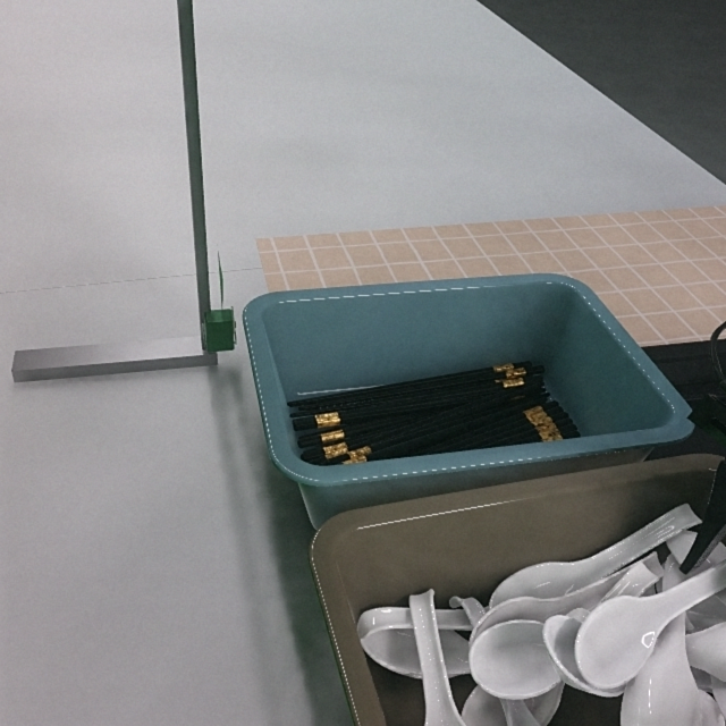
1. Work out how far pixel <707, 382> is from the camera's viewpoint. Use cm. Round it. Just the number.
76
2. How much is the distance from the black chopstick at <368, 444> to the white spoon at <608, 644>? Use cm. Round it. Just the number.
26
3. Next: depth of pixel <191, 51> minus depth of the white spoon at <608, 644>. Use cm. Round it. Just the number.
12
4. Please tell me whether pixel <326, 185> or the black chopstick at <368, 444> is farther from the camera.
pixel <326, 185>
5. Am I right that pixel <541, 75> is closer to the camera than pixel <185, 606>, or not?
no
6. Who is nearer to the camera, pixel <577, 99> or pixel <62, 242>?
pixel <62, 242>
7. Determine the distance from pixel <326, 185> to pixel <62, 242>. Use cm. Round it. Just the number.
34
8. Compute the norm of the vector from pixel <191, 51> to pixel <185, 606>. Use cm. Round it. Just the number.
38
